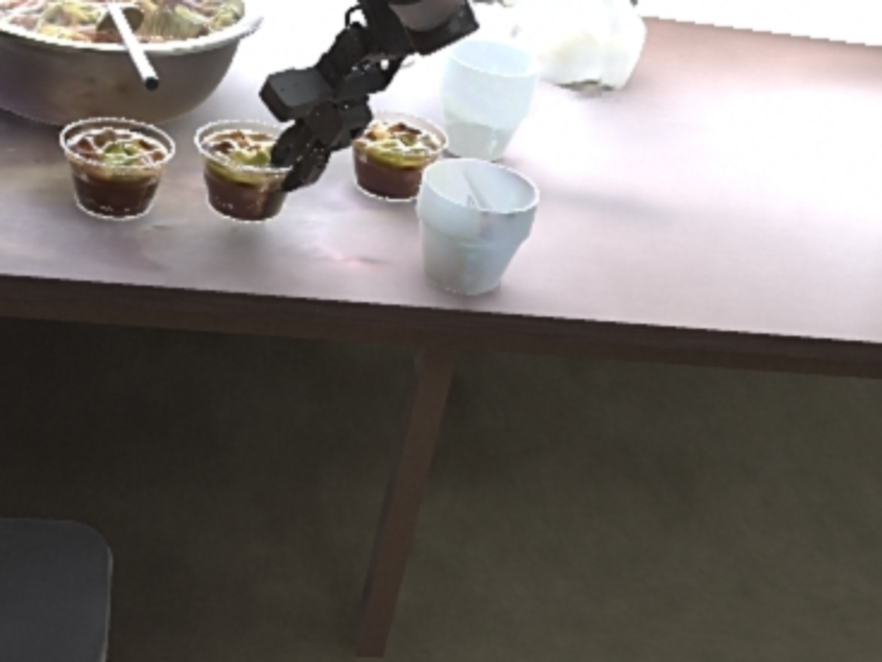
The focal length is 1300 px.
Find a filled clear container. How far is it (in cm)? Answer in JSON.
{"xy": [252, 214], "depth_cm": 164.6}
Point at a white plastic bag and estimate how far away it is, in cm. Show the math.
Pixel: (583, 25)
Edge pixels: (515, 12), (642, 44)
Apparent size = √((642 - 515)² + (44 - 12)²) = 131 px
Real size ≈ 25.1 cm
Distance from the camera = focal length · real size / apparent size = 1300 · 25.1 / 131 = 249.1 cm
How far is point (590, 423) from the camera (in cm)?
279.3
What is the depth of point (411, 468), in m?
1.90
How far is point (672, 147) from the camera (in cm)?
221.4
